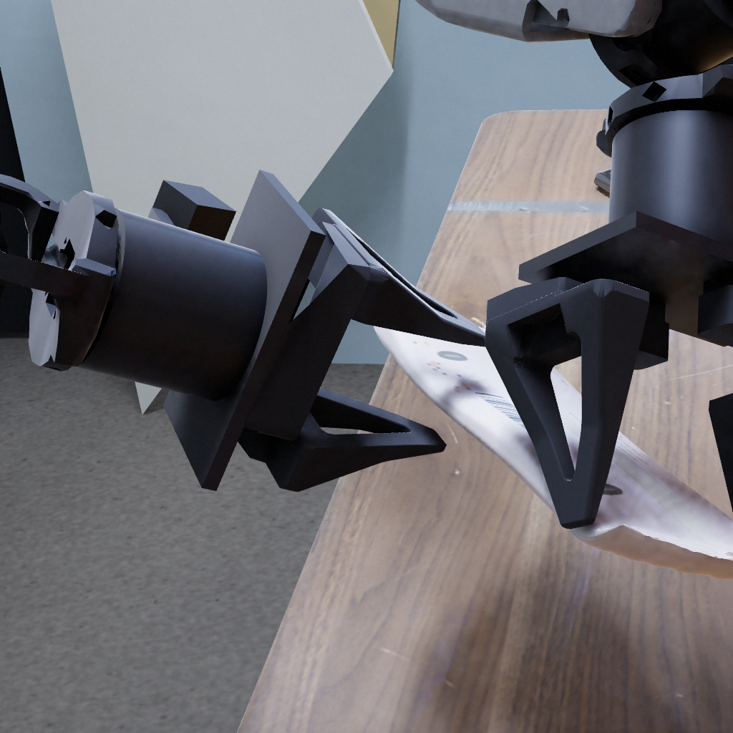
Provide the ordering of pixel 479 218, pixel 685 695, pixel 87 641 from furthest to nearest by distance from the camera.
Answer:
pixel 87 641
pixel 479 218
pixel 685 695

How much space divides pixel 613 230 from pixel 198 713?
1.553 meters

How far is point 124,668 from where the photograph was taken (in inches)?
79.72

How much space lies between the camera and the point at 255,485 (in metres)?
2.398

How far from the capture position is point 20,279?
1.489 ft

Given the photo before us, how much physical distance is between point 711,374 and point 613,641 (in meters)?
0.252

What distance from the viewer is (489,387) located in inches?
22.81

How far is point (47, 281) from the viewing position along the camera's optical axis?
18.01 inches

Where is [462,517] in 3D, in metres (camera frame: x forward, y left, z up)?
(0.764, -0.050, -0.079)

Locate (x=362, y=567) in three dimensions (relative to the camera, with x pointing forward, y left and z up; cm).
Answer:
(73.4, 0.2, -10.1)

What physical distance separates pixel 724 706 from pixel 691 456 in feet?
0.645

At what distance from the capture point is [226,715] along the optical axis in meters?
1.922

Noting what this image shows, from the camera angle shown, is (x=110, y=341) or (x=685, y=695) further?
(x=685, y=695)

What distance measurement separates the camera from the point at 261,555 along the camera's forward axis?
87.71 inches

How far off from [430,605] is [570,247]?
24.9 cm

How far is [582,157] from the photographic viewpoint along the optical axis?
46.89 inches

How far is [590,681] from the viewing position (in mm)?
646

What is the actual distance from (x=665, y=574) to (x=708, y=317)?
230 mm

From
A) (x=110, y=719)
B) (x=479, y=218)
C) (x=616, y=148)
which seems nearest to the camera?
(x=616, y=148)

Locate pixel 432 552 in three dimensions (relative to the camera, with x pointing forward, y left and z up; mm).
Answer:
(740, -33, -94)

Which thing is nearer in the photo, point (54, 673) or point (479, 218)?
point (479, 218)

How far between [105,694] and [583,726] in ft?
4.785
